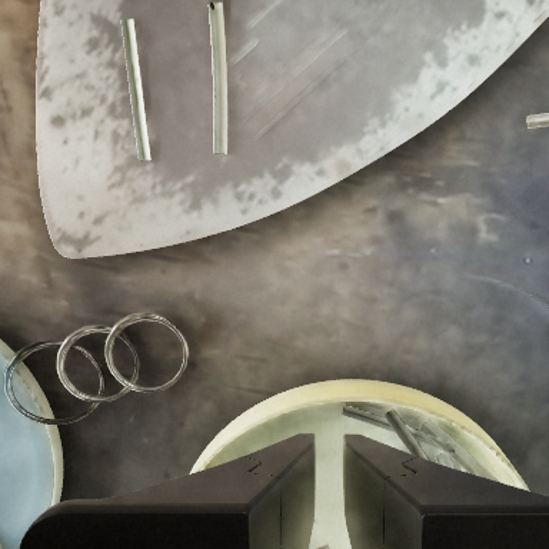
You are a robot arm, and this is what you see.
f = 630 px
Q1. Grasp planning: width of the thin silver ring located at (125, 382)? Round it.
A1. 2 cm

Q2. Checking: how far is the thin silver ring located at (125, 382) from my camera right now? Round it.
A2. 17 cm

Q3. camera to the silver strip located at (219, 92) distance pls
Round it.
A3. 15 cm

